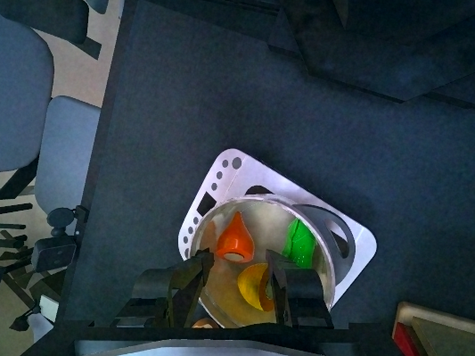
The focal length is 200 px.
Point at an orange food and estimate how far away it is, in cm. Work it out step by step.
Pixel: (227, 249)
Edge pixels: (235, 214), (235, 262)
Size in pixels = 262 - 214 = 48 px
Real size ≈ 4.7 cm
Depth = focal length × real size / size in pixels = 200 × 4.7 / 48 = 19.6 cm
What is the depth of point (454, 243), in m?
0.188
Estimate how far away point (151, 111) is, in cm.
28.1
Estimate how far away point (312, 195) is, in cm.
19.1
